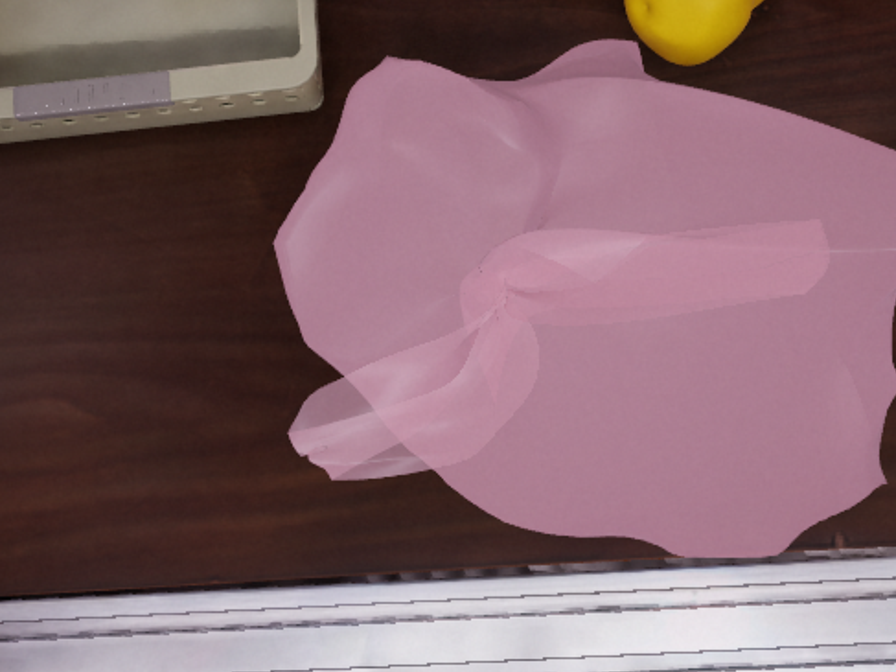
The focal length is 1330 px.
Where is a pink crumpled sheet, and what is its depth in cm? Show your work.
Pixel: (677, 372)
Edge pixels: (607, 535), (718, 94)
Size in the image = √((718 − 607)² + (535 − 94)²) = 455 px
True size ≈ 19.7 cm
Depth = focal length × true size / size in the image = 1330 × 19.7 / 455 = 57.6 cm
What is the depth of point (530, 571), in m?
0.662
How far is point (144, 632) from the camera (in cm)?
66.1
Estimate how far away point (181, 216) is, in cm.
68.8
